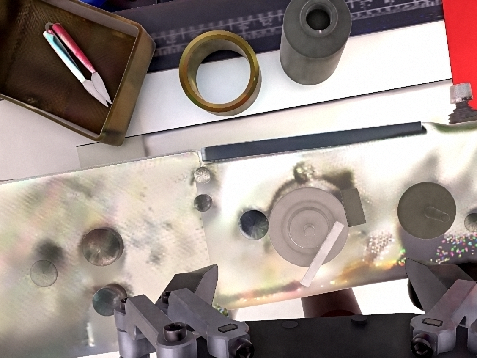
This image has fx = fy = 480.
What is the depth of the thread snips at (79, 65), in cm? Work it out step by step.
True size: about 10.6 cm
Edge pixels: (46, 23), (110, 104)
Size in the image = sqrt((110 - 46)^2 + (104 - 23)^2) = 103 px
Distance = focal length * true size / size in the image = 480 * 10.6 / 103 = 49.4 cm
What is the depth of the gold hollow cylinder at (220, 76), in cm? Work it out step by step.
True size: about 8.2 cm
Edge pixels: (206, 32), (233, 115)
Size in the image = sqrt((233 - 206)^2 + (115 - 32)^2) = 87 px
Distance = focal length * true size / size in the image = 480 * 8.2 / 87 = 45.2 cm
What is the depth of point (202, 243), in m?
0.295
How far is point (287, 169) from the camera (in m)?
0.289
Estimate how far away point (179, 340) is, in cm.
11.7
